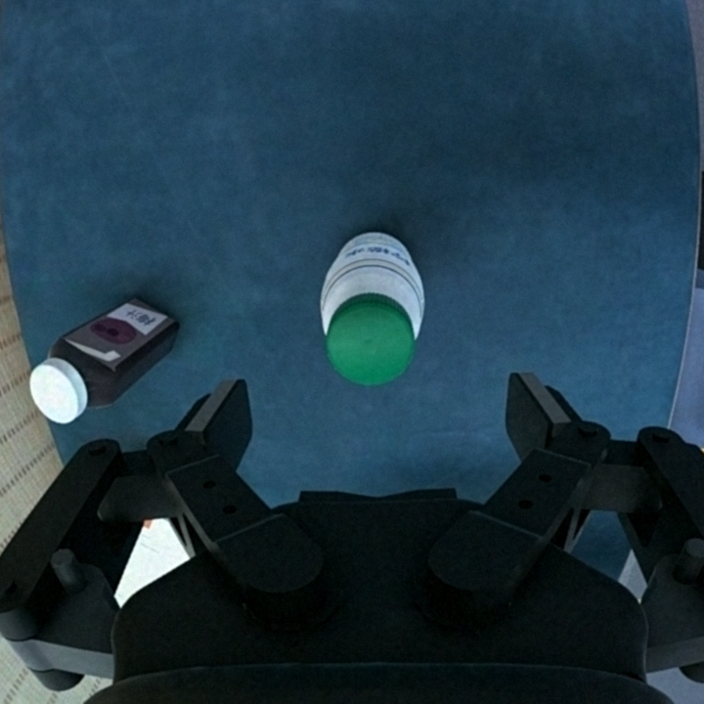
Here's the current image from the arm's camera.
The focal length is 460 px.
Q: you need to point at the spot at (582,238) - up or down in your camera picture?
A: Up
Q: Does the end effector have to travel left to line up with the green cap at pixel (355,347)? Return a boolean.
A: True
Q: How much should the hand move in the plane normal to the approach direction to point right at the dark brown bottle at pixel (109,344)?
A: Left 205 millimetres / down 38 millimetres
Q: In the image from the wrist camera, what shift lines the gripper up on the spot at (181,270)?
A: Left 179 millimetres / up 1 millimetre
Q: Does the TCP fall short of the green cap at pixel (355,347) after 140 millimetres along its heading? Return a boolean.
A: False
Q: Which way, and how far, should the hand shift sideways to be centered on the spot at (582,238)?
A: Right 185 millimetres
